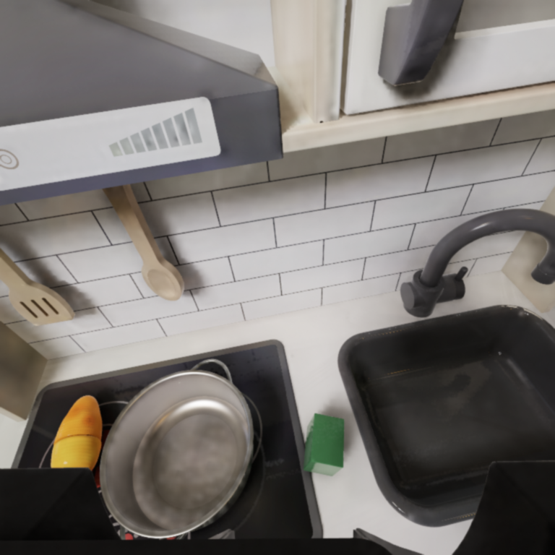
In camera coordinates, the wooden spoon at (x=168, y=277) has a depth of 28.8 cm.
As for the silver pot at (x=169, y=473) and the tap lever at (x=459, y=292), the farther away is the tap lever.
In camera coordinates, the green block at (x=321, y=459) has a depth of 25.0 cm.
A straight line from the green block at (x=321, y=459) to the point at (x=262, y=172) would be 23.5 cm long.
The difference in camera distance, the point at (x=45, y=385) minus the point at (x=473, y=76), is 21.8 cm.
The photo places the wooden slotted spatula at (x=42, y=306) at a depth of 29.0 cm.
